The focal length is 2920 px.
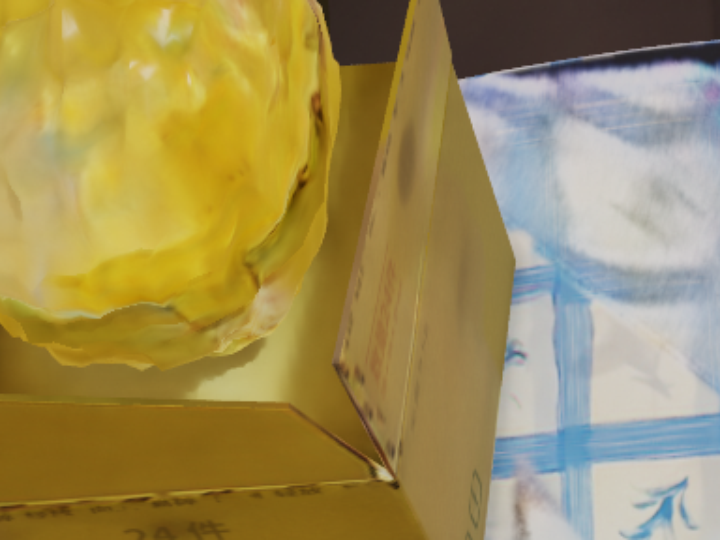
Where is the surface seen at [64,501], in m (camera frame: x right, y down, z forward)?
(-0.173, 0.135, 1.705)

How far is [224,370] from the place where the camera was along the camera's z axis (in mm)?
1732

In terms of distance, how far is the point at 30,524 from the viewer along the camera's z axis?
1.734 m

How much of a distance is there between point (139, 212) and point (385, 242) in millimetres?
168

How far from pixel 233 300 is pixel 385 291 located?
0.094 m

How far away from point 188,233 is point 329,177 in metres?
0.248

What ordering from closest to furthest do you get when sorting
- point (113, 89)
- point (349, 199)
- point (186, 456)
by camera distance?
point (113, 89) < point (186, 456) < point (349, 199)

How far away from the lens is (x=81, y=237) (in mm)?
1545

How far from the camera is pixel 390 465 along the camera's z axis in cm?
166.3

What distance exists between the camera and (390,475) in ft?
5.488

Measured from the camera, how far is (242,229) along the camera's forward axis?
1.575 m

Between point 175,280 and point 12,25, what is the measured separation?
162 mm

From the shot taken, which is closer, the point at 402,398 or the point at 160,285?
the point at 160,285

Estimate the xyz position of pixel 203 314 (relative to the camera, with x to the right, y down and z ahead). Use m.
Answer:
(-0.086, 0.024, 1.606)

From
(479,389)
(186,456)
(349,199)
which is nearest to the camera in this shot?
(186,456)

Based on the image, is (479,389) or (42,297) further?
(479,389)

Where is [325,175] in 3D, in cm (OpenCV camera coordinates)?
(-2.0, -5.3, 164.2)

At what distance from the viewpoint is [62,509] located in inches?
67.51

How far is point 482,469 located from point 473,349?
8.9cm

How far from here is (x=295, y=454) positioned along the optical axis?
1633mm

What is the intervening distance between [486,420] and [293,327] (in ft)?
0.797

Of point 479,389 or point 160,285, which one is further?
point 479,389

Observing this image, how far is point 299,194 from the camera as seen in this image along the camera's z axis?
161.8 cm
